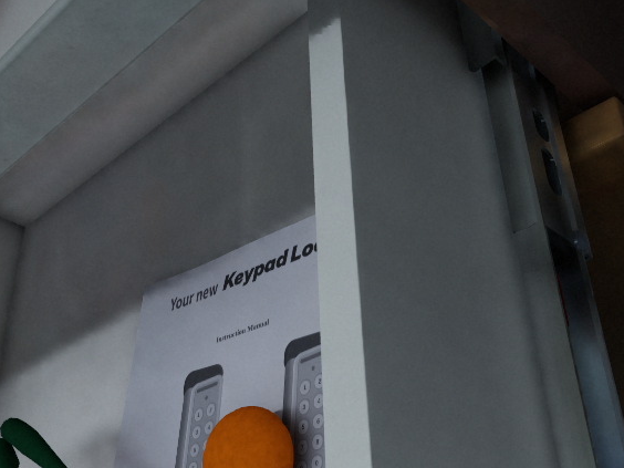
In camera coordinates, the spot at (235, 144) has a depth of 0.446 m.
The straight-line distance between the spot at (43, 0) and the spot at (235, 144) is 0.207 m.
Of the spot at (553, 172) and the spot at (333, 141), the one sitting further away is the spot at (553, 172).
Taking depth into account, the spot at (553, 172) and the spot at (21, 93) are 0.184 m apart.
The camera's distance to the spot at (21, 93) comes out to 0.263 m.
